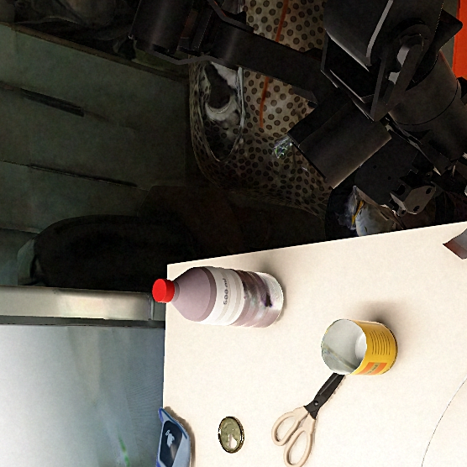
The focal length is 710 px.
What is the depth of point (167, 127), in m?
2.296
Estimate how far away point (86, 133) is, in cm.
211.6
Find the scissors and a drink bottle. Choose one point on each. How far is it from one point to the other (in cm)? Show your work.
Scissors: at (311, 408), depth ≈ 91.5 cm
Drink bottle: at (241, 308), depth ≈ 92.9 cm
Gap in the image plane ≈ 15.6 cm
Depth gap = 92.9 - 91.5 = 1.4 cm
Straight-line distance = √(gap in the image plane² + depth gap²) = √(15.6² + 1.4²) = 15.7 cm
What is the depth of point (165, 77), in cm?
230.2
